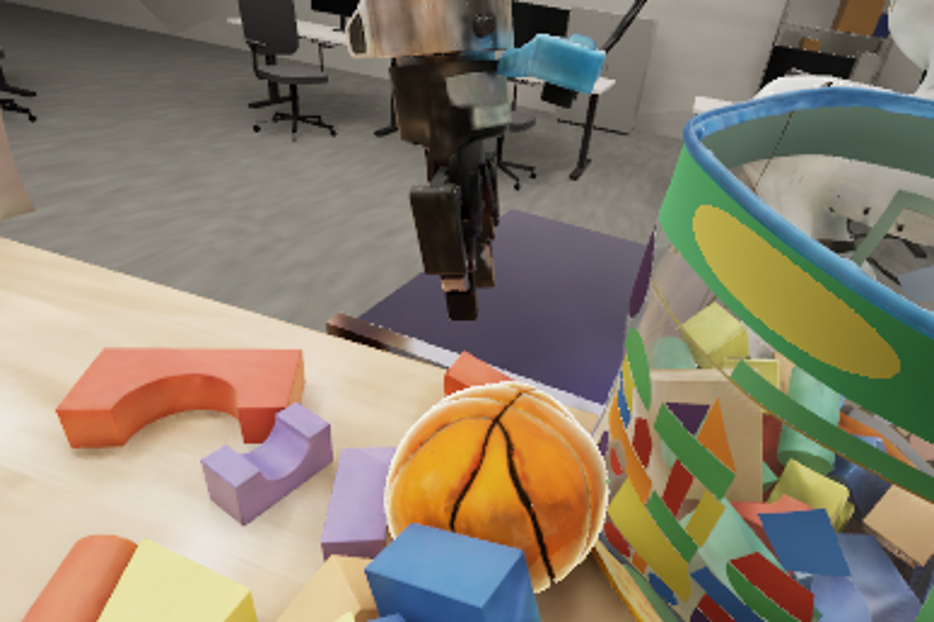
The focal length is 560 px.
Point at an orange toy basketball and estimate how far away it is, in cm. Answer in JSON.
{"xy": [549, 480], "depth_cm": 30.6}
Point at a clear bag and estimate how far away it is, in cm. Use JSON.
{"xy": [889, 353], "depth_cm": 17.9}
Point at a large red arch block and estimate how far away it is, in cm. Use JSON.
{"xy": [102, 406], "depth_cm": 39.0}
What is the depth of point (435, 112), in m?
0.336
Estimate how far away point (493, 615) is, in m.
0.245
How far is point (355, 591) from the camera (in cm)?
28.8
